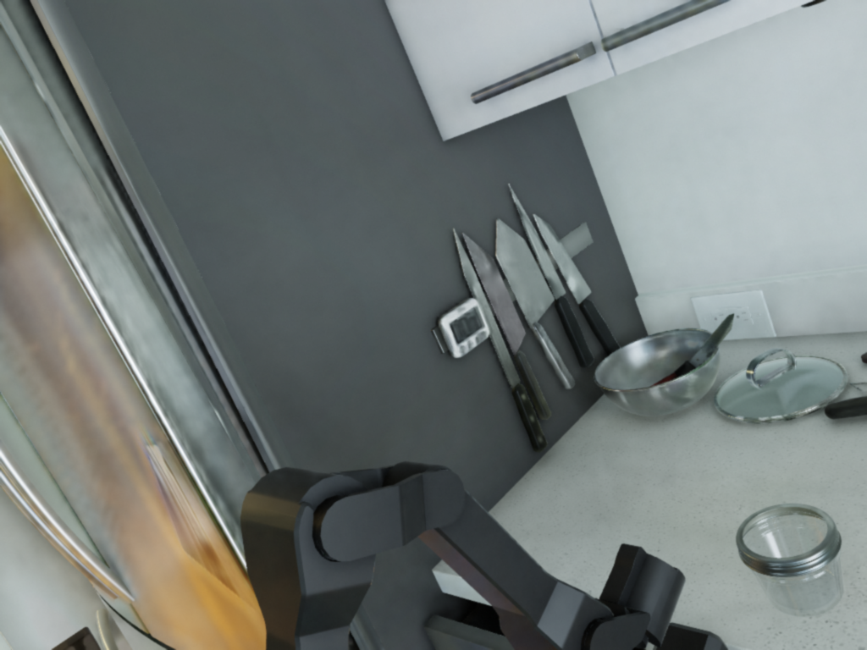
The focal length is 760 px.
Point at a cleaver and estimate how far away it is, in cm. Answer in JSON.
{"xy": [517, 262], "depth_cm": 116.2}
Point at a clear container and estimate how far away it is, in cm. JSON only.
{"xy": [789, 593], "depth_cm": 68.1}
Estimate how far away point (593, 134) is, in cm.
129.4
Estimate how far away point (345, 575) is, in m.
0.420
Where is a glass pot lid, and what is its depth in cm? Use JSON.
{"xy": [766, 397], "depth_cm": 102.4}
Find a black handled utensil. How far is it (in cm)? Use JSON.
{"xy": [858, 409], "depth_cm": 92.5}
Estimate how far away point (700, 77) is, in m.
1.128
